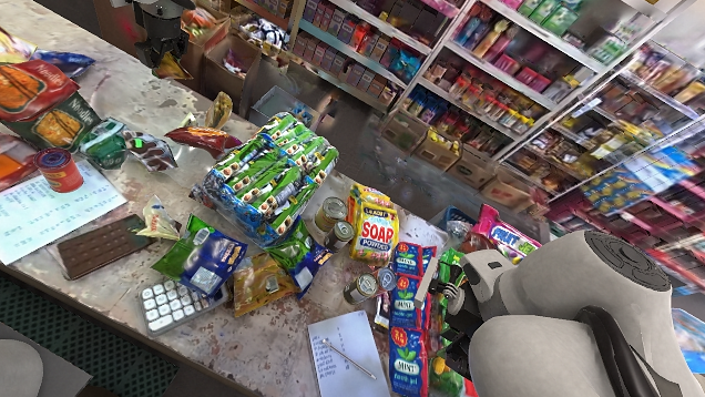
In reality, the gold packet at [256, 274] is 11.8 centimeters wide.
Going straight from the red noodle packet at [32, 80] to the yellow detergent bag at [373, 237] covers 82.5 centimeters.
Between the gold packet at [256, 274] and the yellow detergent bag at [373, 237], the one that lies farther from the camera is the yellow detergent bag.
